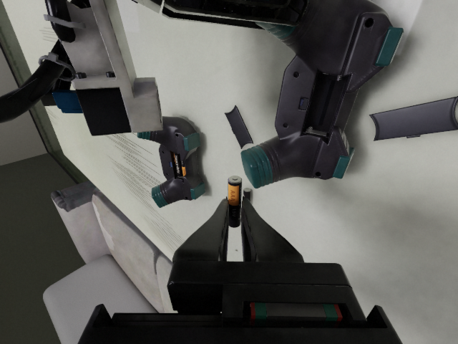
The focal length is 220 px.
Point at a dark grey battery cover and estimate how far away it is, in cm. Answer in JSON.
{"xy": [403, 120], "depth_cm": 16.4}
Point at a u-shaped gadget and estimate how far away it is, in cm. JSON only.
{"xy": [346, 46], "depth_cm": 14.5}
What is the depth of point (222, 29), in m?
0.240
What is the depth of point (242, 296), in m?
0.075
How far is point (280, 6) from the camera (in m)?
0.120
